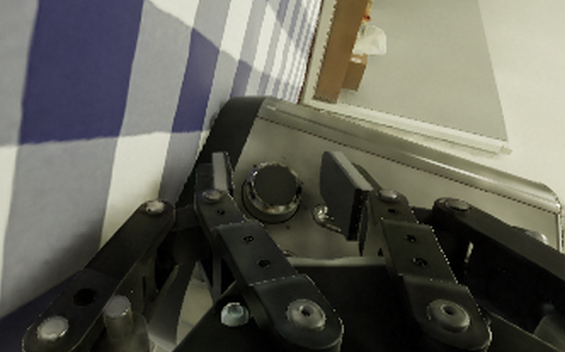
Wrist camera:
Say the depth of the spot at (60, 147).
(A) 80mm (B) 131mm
A
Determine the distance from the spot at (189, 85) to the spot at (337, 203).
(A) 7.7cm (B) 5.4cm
A
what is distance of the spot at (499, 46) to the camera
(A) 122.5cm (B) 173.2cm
B
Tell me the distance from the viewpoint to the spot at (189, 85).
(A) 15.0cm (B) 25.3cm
A
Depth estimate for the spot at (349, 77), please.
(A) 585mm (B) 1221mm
B
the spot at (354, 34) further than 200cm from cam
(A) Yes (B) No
B
